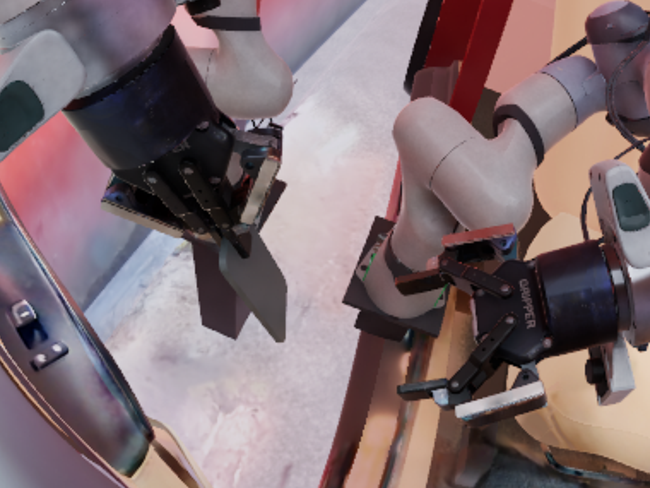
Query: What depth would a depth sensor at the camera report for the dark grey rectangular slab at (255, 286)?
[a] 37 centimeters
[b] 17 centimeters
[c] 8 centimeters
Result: [a] 37 centimeters
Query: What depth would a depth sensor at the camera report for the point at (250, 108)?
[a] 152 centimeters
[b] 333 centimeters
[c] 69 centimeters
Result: [c] 69 centimeters
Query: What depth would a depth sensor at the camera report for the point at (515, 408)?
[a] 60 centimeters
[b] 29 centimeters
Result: [b] 29 centimeters
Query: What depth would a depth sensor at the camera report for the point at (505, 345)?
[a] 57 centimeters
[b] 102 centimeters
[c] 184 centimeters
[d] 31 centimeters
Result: [d] 31 centimeters
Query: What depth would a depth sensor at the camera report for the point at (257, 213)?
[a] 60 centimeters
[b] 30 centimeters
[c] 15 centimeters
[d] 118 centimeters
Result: [b] 30 centimeters
